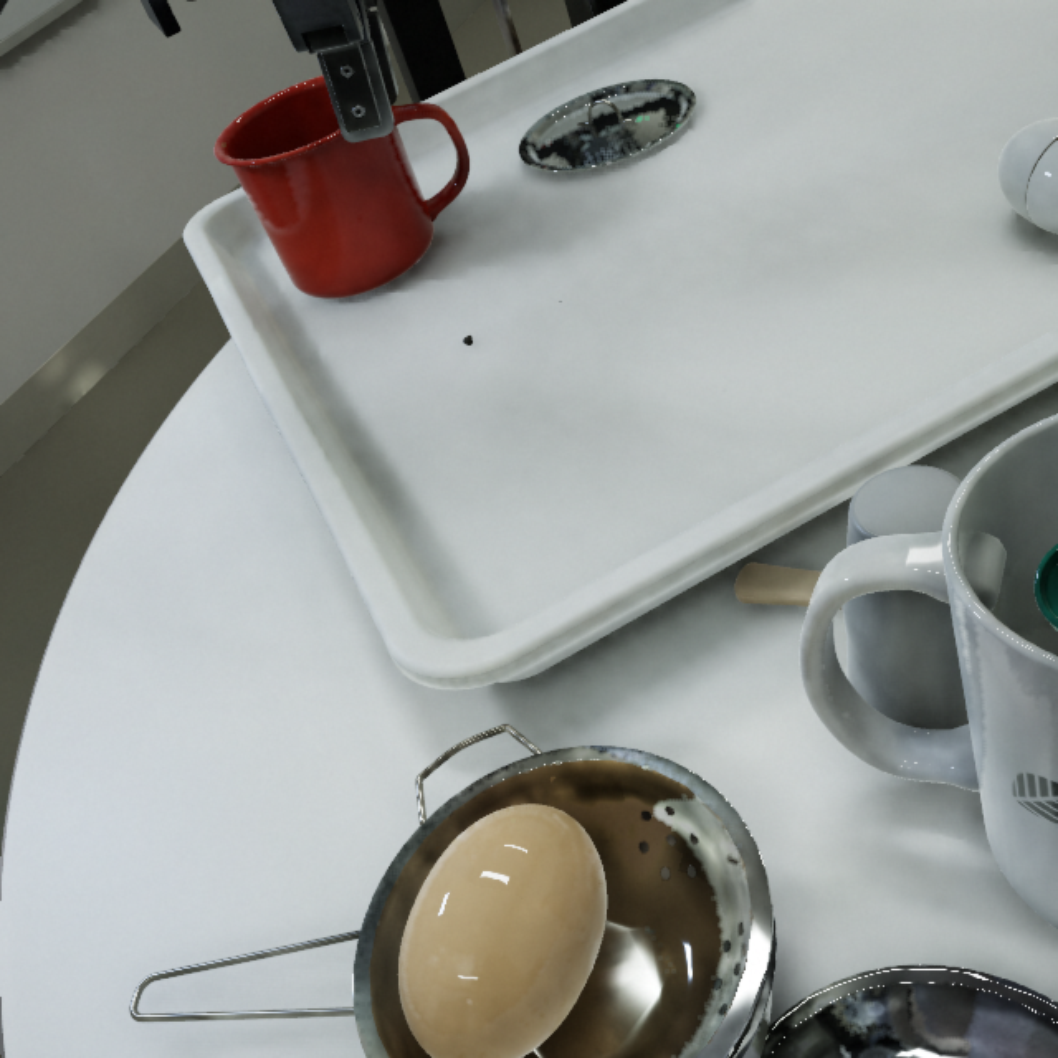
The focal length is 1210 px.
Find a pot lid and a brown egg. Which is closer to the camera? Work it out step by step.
Pot lid: at (582, 134), depth ≈ 66.0 cm
Brown egg: at (503, 911), depth ≈ 26.8 cm
Compare the depths: 26.8 < 66.0
Closer to the camera: brown egg
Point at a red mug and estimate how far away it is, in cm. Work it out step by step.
Location: (384, 228)
Opposite edges: (264, 228), (450, 115)
Apparent span = sqrt((450 - 264)^2 + (228 - 115)^2) = 218 px
Physical span ≈ 10.7 cm
Depth = focal length * physical span / apparent span = 1210 * 10.7 / 218 = 59.4 cm
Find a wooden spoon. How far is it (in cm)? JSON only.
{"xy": [799, 582], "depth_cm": 37.3}
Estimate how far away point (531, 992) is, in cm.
26.4
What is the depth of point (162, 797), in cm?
39.8
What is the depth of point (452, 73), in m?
1.562
